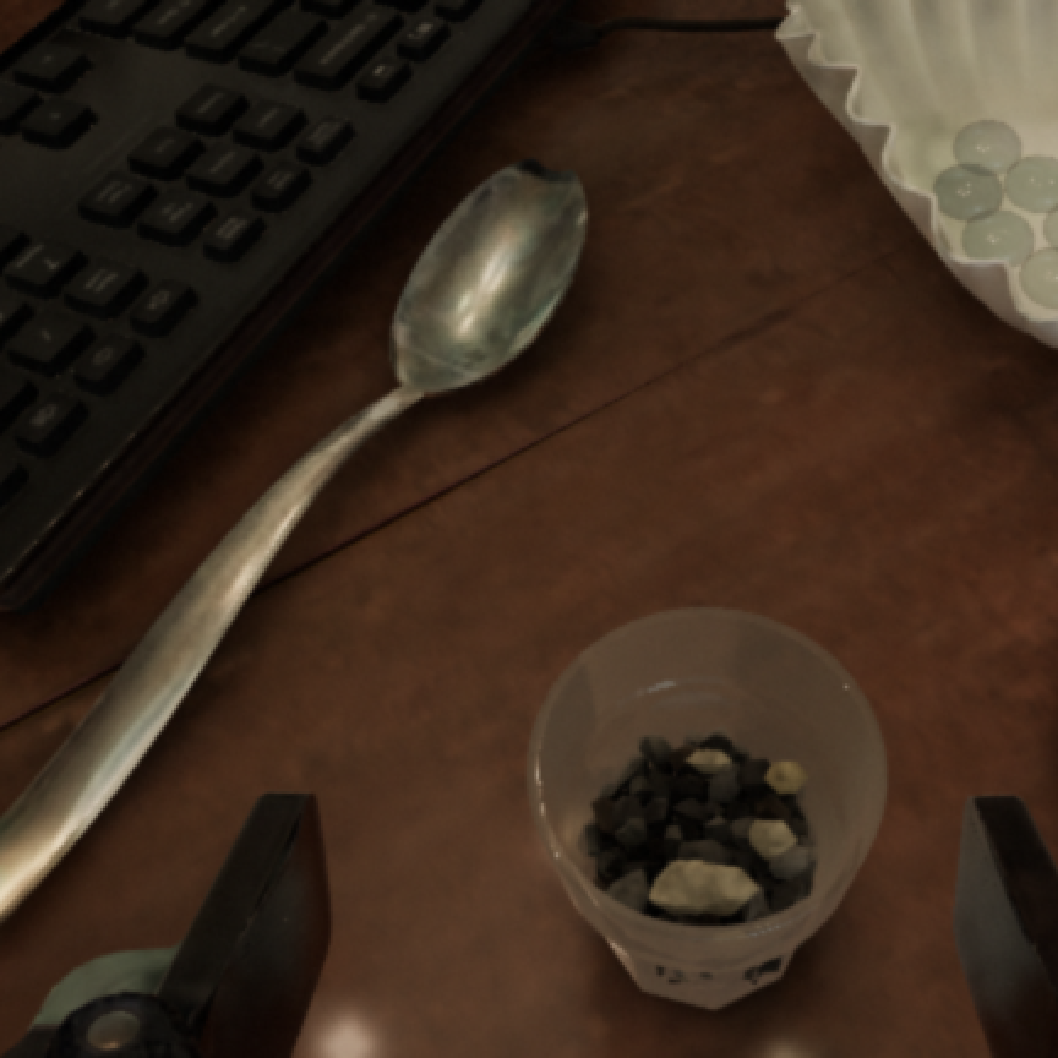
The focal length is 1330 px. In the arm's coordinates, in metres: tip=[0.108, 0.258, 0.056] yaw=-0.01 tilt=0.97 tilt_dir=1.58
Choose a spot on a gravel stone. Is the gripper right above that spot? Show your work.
Gravel stone: pixel (598, 846)
Going straight down, the gripper lands at: (651, 932)
Gap right in the picture ≈ -0.009 m
Gap up in the picture ≈ 0.014 m
Picture right, in the arm's axes = (cos(yaw), sin(yaw)) = (cos(-0.01), sin(-0.01)) = (1.000, -0.010)
Picture up, in the arm's axes = (-sin(yaw), cos(yaw)) = (0.010, 1.000)
Move = gap right × picture right + gap up × picture up = -0.009 × (1.000, -0.010) + 0.014 × (0.010, 1.000) = (-0.009, 0.014) m
New position = tip + move = (0.108, 0.258) + (-0.009, 0.014) = (0.099, 0.272) m
Distance to move = √((-0.009)² + 0.014²) = 0.017 m
Lined up (within 0.02 m)? 0.017 < 0.02, so yes
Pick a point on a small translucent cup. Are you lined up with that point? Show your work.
Small translucent cup: pixel (765, 664)
Going straight down, the gripper lands at: (651, 932)
Gap right in the picture ≈ 0.019 m
Gap up in the picture ≈ 0.035 m
Picture right, in the arm's axes = (cos(yaw), sin(yaw)) = (cos(-0.01), sin(-0.01)) = (1.000, -0.010)
Picture up, in the arm's axes = (-sin(yaw), cos(yaw)) = (0.010, 1.000)
Move = gap right × picture right + gap up × picture up = 0.019 × (1.000, -0.010) + 0.035 × (0.010, 1.000) = (0.019, 0.035) m
New position = tip + move = (0.108, 0.258) + (0.019, 0.035) = (0.127, 0.293) m
Distance to move = √(0.019² + 0.035²) = 0.040 m
Lined up (within 0.02 m)? 0.040 ≥ 0.02, so no
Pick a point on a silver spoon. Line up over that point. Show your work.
Silver spoon: pixel (498, 265)
Going straight down, the gripper lands at: (651, 932)
Gap right in the picture ≈ -0.040 m
Gap up in the picture ≈ 0.174 m
Picture right, in the arm's axes = (cos(yaw), sin(yaw)) = (cos(-0.01), sin(-0.01)) = (1.000, -0.010)
Picture up, in the arm's axes = (-sin(yaw), cos(yaw)) = (0.010, 1.000)
Move = gap right × picture right + gap up × picture up = -0.040 × (1.000, -0.010) + 0.174 × (0.010, 1.000) = (-0.038, 0.174) m
New position = tip + move = (0.108, 0.258) + (-0.038, 0.174) = (0.070, 0.432) m
Distance to move = √((-0.038)² + 0.174²) = 0.178 m
Lined up before the move (within 0.02 m)? 0.178 ≥ 0.02, so no
